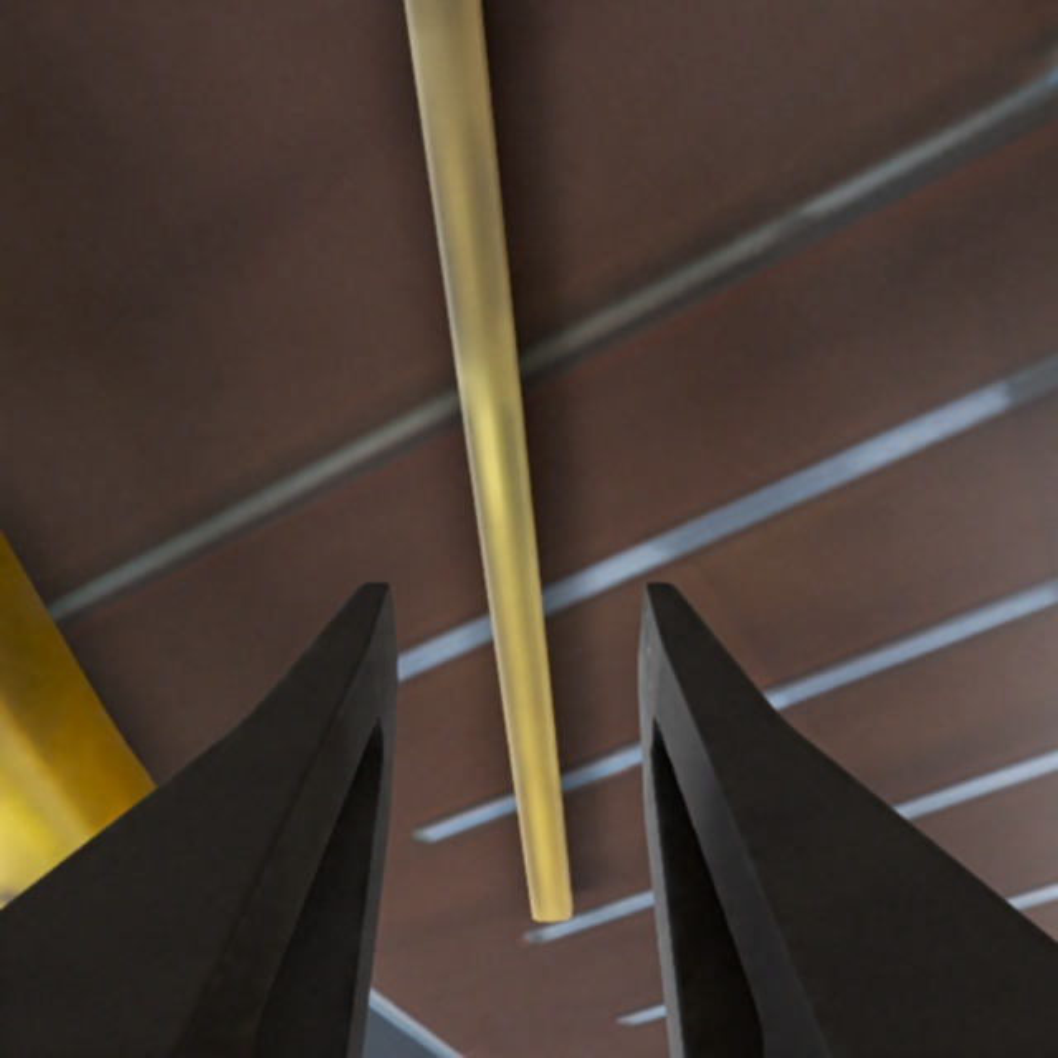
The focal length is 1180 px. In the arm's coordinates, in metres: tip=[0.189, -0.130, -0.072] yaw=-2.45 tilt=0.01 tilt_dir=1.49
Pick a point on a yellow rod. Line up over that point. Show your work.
Yellow rod: pixel (433, 55)
Where the gripper would land: (519, 532)
Gap right in the picture ≈ -0.008 m
Gap up in the picture ≈ 0.057 m
Picture right, in the arm's axes = (cos(yaw), sin(yaw)) = (cos(-2.45), sin(-2.45)) = (-0.770, -0.638)
Picture up, in the arm's axes = (-sin(yaw), cos(yaw)) = (0.638, -0.770)
Move = gap right × picture right + gap up × picture up = -0.008 × (-0.770, -0.638) + 0.057 × (0.638, -0.770) = (0.043, -0.039) m
Goal = tip + move = (0.189, -0.130) + (0.043, -0.039) = (0.232, -0.169) m
Length of the move = √(0.043² + (-0.039)²) = 0.058 m
Lined up before the move (within 0.02 m)? 0.058 ≥ 0.02, so no
